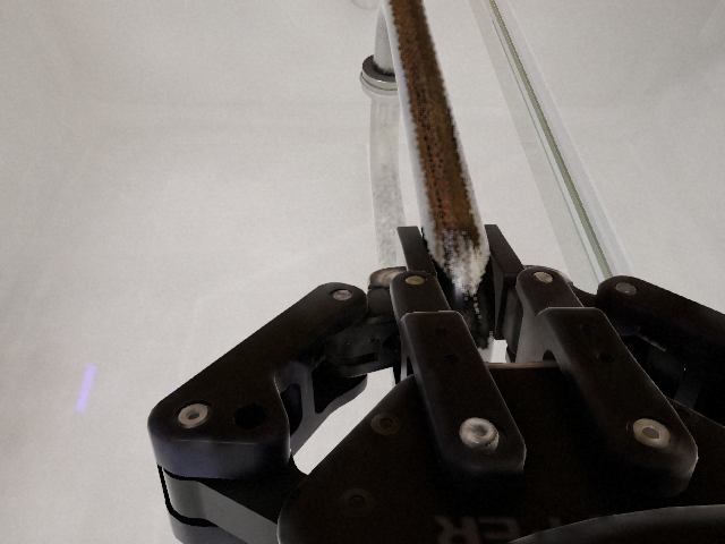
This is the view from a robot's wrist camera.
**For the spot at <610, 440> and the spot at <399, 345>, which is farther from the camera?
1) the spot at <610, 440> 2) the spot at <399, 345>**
2

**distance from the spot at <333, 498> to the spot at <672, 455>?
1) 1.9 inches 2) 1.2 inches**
1

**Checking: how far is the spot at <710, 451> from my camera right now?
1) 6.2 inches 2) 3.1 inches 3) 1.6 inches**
2

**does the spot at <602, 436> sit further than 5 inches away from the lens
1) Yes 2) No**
2

